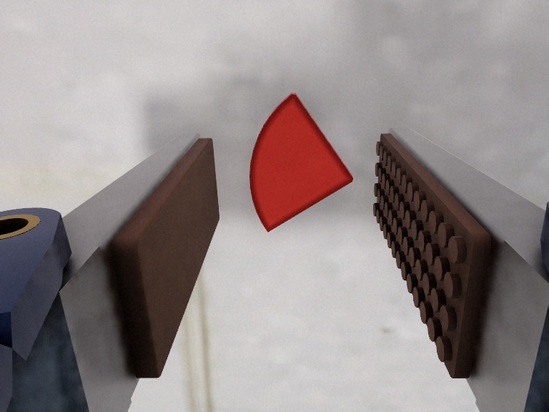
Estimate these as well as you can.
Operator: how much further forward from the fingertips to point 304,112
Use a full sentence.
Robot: Looking down the gripper's axis, the fingertips are behind point 304,112 by 0.6 centimetres.
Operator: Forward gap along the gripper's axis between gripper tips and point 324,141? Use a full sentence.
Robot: Only counting the approach direction, point 324,141 is forward of the fingertip plane by 0.6 centimetres.
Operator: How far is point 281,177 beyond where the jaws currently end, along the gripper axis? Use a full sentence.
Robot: In the pointing direction, the distance still to close between the jaws and point 281,177 is 0.6 centimetres.
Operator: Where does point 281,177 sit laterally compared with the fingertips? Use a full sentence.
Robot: With respect to the gripper tips, the lateral displacement of point 281,177 is 0.3 centimetres to the left.
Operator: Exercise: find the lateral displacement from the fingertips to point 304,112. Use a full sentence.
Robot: Seen from the wrist camera, point 304,112 is offset from the fingertips by 0.2 centimetres to the right.
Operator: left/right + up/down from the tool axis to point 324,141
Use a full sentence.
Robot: For the TCP to aim directly at point 324,141, the required in-plane correction is 0.7 centimetres to the right and 0.7 centimetres up.
